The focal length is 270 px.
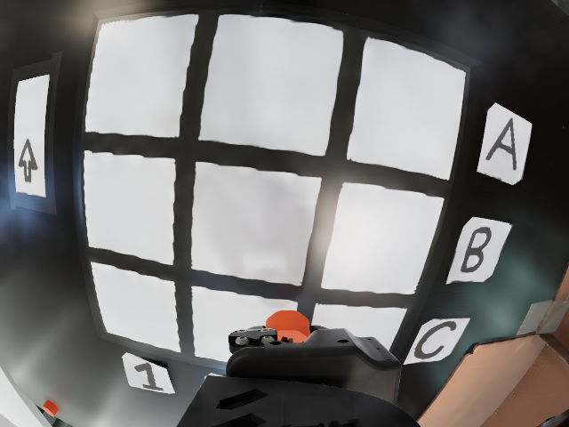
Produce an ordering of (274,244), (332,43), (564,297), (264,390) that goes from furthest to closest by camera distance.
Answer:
(564,297) → (274,244) → (332,43) → (264,390)

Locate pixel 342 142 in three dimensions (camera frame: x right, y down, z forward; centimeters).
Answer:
(3.9, -4.7, 17.4)

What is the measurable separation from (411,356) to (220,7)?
1.131 ft

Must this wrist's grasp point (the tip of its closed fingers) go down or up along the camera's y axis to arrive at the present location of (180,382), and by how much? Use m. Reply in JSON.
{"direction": "down", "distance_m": 0.103}

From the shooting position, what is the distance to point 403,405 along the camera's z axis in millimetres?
260

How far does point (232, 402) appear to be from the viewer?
6.5cm

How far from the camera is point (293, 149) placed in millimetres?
175

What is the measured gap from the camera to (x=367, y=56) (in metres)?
0.16

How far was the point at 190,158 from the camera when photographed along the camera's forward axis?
17.6 cm

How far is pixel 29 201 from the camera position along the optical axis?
184 mm

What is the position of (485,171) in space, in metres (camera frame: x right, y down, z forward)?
(0.164, -0.034, 0.179)

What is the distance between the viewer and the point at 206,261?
0.650 ft

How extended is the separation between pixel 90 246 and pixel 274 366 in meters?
0.20

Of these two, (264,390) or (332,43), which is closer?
(264,390)

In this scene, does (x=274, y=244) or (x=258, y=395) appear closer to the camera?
(x=258, y=395)

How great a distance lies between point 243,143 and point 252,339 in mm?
122

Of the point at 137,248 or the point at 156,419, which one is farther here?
the point at 156,419

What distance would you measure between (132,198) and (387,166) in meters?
0.19

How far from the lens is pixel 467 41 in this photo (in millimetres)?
149

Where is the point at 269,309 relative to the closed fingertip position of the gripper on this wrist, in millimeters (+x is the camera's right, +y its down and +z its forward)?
(-15, -5, 30)

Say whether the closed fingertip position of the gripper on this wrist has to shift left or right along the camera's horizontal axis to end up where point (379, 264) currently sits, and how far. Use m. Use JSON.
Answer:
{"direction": "right", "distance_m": 0.070}

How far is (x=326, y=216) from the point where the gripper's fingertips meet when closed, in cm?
8.4

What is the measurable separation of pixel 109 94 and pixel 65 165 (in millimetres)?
74

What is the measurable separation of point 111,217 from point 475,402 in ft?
1.69

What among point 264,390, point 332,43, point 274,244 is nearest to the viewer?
point 264,390

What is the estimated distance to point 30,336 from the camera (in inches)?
9.45

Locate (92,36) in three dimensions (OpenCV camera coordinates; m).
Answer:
(-0.152, -0.141, 0.146)
